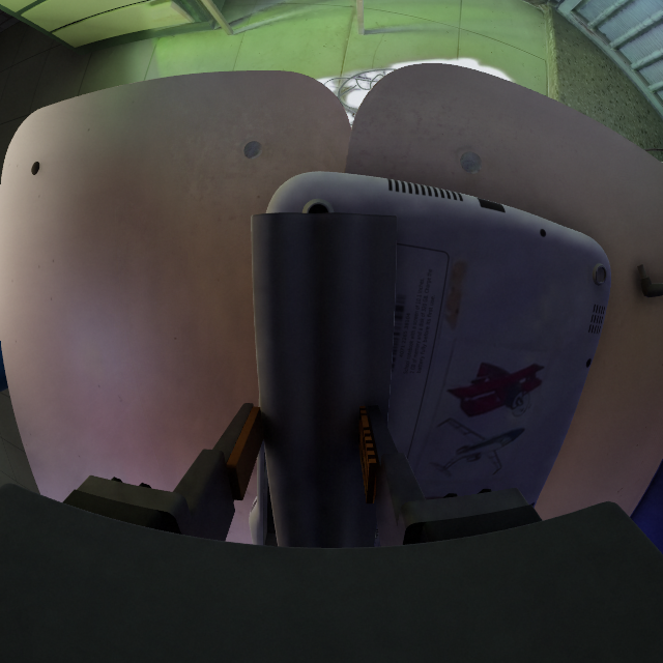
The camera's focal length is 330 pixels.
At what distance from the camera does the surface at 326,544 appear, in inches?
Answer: 5 inches.
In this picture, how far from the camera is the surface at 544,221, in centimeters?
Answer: 14 centimeters.
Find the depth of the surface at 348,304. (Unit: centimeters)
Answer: 11 centimeters.
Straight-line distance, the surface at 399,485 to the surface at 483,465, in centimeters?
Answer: 13 centimeters.
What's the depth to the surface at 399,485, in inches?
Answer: 3 inches.
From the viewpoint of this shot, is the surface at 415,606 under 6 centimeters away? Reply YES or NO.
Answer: YES.
